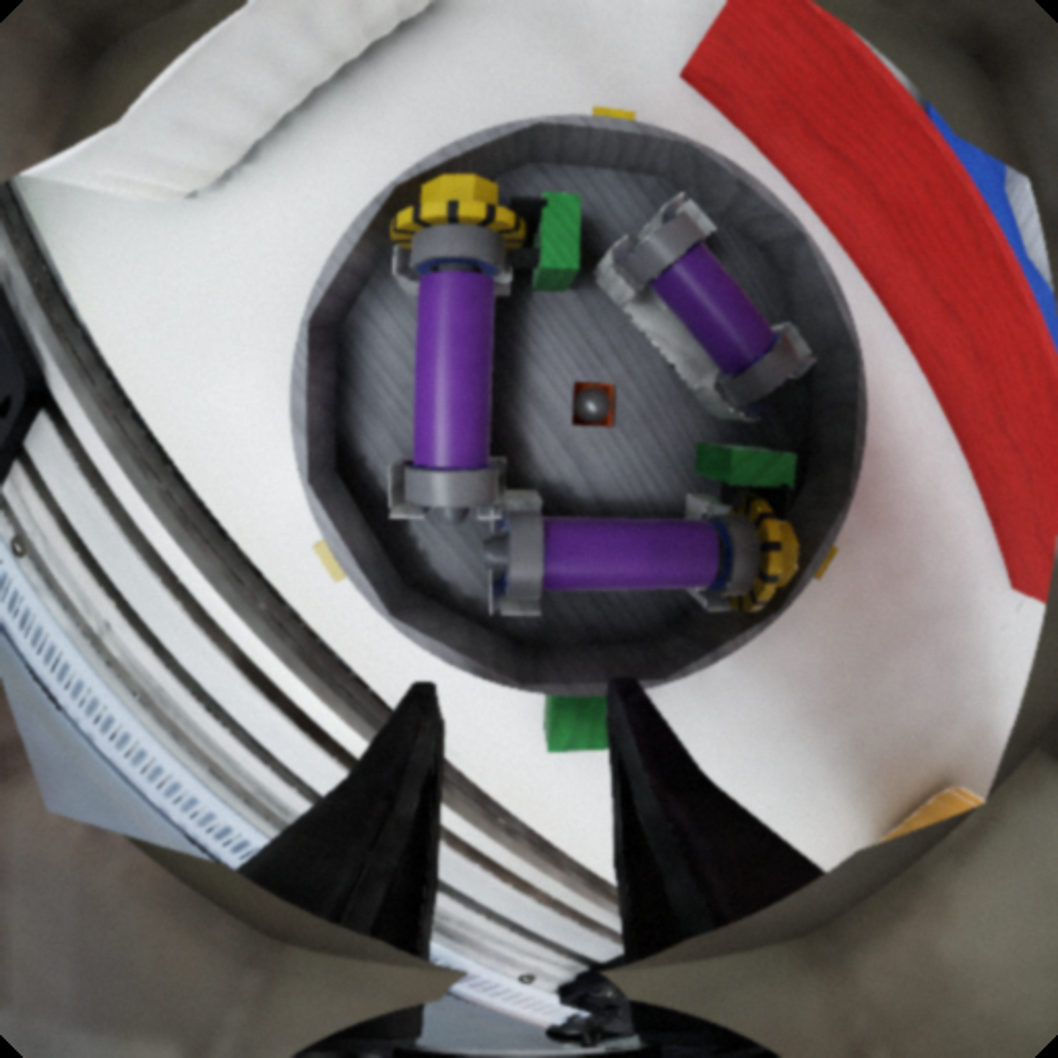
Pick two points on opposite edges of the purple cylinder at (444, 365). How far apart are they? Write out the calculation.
Physical size ~ 1.7 cm
Opposite edges: (415, 364), (491, 367)
Size in pixels = sqrt((491 - 415)**2 + (367 - 364)**2) = 76 px
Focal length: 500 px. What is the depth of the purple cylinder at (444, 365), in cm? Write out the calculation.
Depth = focal length * physical size / size in pixels = 500 * 1.7 / 76 = 11.2 cm
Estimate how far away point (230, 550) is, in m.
0.180
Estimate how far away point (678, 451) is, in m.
0.139
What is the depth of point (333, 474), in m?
0.130
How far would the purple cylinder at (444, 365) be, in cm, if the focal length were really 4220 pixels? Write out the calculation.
Depth = focal length * physical size / size in pixels = 4220 * 1.7 / 76 = 94.4 cm
